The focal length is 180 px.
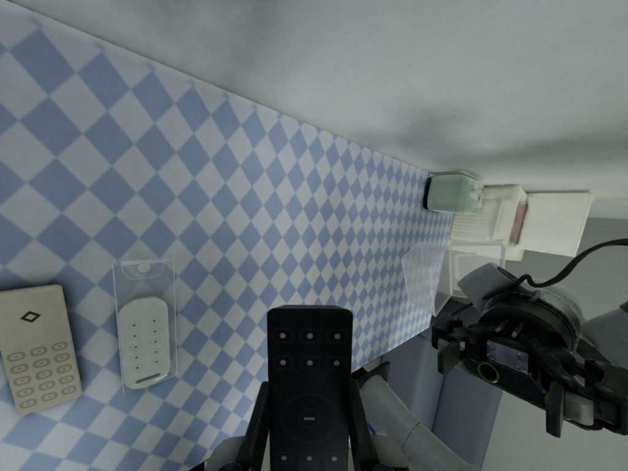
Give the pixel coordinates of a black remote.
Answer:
(305,427)

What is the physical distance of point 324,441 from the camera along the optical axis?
0.10 m

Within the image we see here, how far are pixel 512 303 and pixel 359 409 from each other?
287mm

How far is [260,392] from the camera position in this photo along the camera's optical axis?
0.10m

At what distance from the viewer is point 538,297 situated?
237 mm

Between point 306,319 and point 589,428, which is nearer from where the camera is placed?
point 306,319

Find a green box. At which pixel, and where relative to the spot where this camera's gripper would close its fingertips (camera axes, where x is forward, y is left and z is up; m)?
(434,183), offset (0.441, -0.365, 0.253)

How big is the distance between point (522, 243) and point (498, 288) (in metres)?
0.65

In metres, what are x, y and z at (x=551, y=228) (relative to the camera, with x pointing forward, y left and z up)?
(0.637, -0.822, 0.024)

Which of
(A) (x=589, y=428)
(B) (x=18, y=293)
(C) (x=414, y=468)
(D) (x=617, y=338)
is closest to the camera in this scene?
(B) (x=18, y=293)

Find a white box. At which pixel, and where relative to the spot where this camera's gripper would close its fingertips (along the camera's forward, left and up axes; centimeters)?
(562, 229), offset (50.5, -83.7, 11.5)

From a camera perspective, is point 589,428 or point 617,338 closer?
point 589,428

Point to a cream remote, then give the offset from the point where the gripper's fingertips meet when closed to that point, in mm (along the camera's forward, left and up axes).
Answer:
(43,367), offset (82, 284, -45)

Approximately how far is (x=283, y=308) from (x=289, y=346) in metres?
0.02

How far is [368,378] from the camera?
1.867 feet

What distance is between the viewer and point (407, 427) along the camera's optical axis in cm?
46.3

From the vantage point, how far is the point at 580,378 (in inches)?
9.90

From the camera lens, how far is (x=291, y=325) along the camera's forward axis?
95 millimetres

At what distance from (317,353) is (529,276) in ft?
1.07

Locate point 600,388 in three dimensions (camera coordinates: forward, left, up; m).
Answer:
(0.141, -0.219, -0.117)

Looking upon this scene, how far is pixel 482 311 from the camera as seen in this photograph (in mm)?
298
